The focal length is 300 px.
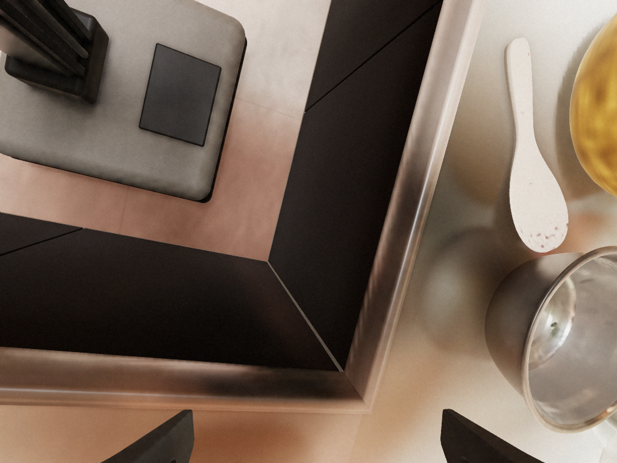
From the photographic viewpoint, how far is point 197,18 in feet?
2.368

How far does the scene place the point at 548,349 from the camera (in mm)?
346

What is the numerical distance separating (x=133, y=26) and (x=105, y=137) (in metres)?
0.257

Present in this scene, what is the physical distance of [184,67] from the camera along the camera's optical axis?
723 millimetres

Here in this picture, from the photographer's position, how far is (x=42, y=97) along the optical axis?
65.9 cm

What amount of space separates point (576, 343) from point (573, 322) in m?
0.023

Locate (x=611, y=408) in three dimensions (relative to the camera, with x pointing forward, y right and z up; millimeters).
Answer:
(291, 290, -169)

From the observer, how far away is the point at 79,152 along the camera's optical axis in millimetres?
693

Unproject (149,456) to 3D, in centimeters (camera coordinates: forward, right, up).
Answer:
(8.0, -4.2, -5.9)

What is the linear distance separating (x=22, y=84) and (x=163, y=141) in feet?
0.944

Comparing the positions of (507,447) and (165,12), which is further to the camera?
(165,12)

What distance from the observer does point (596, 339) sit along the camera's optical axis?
0.328 meters

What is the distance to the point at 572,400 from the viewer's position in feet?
1.004

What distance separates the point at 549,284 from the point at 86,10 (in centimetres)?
95.0

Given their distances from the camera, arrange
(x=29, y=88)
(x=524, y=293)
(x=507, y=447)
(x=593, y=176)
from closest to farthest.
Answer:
1. (x=507, y=447)
2. (x=524, y=293)
3. (x=593, y=176)
4. (x=29, y=88)

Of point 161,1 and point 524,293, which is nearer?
point 524,293

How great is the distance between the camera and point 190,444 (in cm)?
10.6
